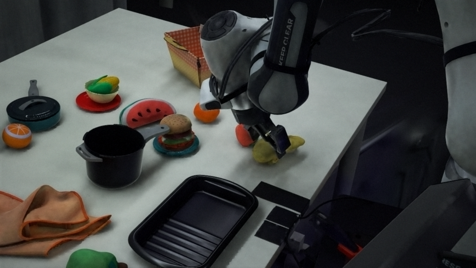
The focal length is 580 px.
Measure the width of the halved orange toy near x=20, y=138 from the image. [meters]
0.058 m
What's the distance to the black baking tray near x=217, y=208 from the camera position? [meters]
Looks like 1.094 m.
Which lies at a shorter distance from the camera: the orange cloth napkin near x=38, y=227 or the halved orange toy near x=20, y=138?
The orange cloth napkin is the nearer one.
